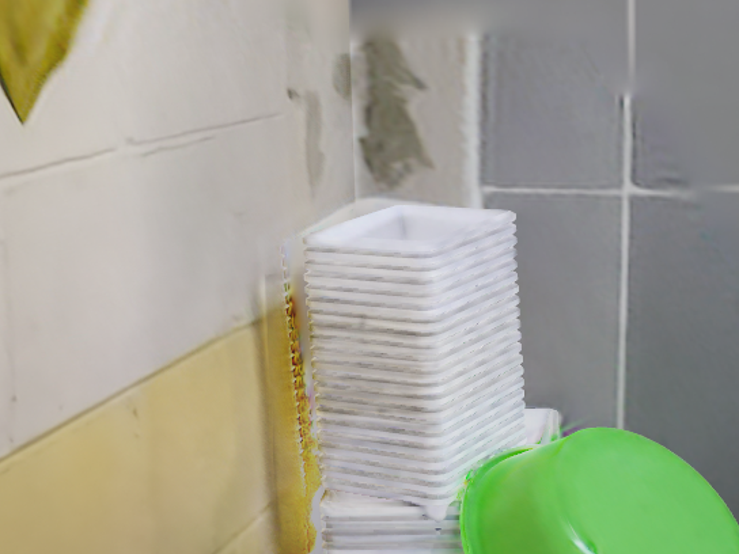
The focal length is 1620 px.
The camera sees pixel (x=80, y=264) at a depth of 1.3 metres.
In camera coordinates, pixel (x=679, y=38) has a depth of 1.8 metres.
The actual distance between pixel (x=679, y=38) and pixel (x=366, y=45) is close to 0.4 metres.
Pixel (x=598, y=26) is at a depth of 1.8 metres.
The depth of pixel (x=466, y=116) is 1.9 metres.
